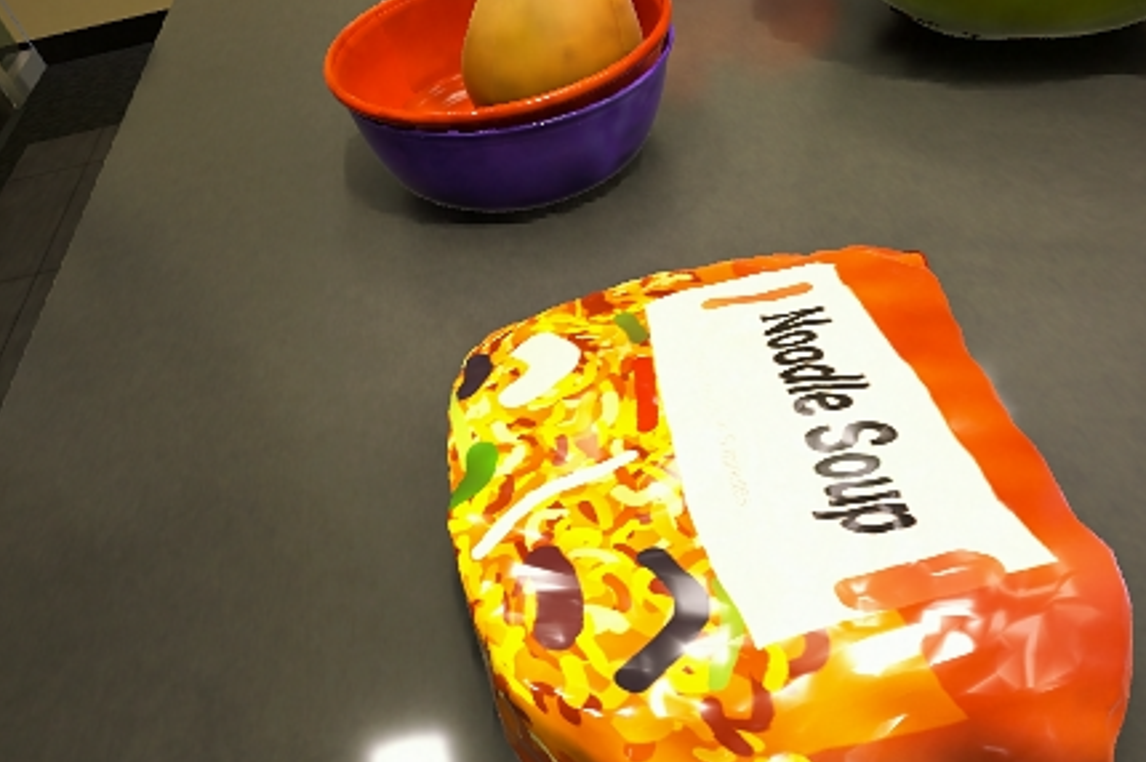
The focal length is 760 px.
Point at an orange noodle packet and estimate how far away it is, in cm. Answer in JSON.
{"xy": [899, 595], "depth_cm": 14.6}
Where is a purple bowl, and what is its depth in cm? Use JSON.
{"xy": [473, 169], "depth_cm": 27.9}
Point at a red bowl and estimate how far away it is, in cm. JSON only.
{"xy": [398, 41], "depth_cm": 34.2}
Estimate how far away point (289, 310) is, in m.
0.291
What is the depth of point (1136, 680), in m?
0.166
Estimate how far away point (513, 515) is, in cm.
16.9
